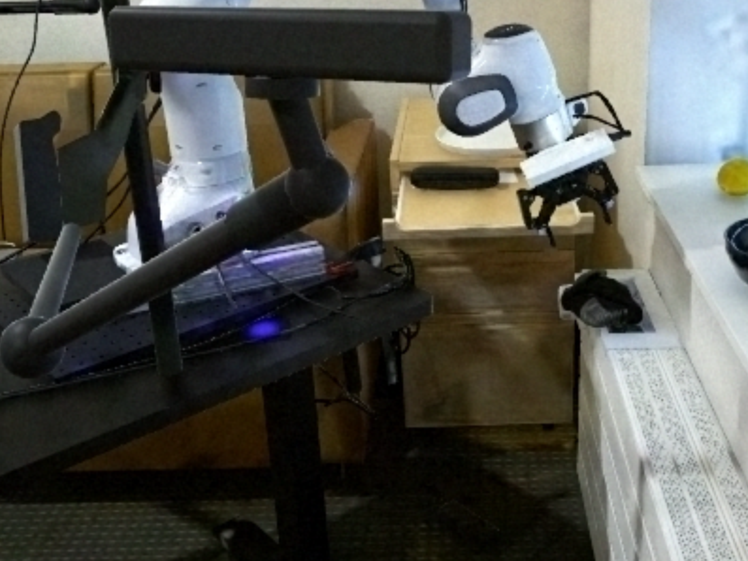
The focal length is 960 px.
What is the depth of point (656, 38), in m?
1.71
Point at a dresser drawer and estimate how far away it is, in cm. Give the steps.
Location: (455, 347)
Edge pixels: (403, 371), (572, 365)
Apparent size = √((572 - 403)² + (371 - 365)²) = 169 px
Real size ≈ 38.2 cm
Distance = focal length · real size / apparent size = 960 · 38.2 / 169 = 217.0 cm
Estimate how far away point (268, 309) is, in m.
1.35
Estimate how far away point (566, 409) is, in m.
2.21
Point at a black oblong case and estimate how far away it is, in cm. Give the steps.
Location: (479, 174)
Edge pixels: (409, 177), (499, 177)
Apparent size = 499 - 409 = 90 px
Real size ≈ 18.2 cm
Distance = focal length · real size / apparent size = 960 · 18.2 / 90 = 194.1 cm
